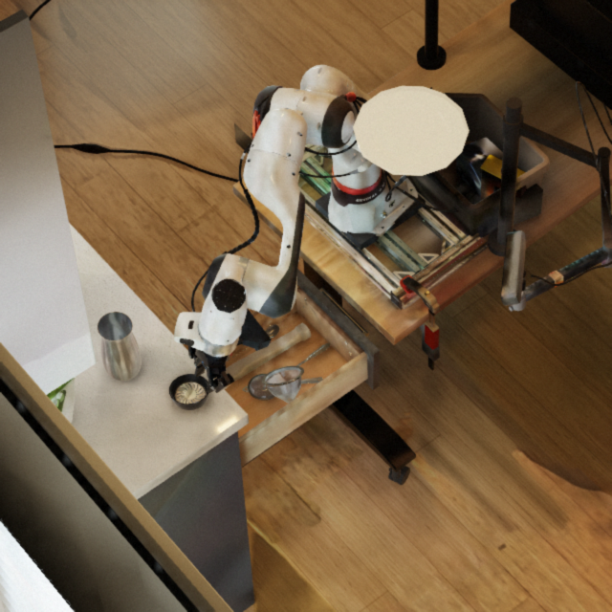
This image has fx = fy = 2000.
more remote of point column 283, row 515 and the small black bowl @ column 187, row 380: point column 283, row 515
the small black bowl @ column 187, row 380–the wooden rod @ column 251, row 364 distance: 1.3 feet
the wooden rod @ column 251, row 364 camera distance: 15.6 feet
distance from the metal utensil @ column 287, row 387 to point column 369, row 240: 1.3 feet
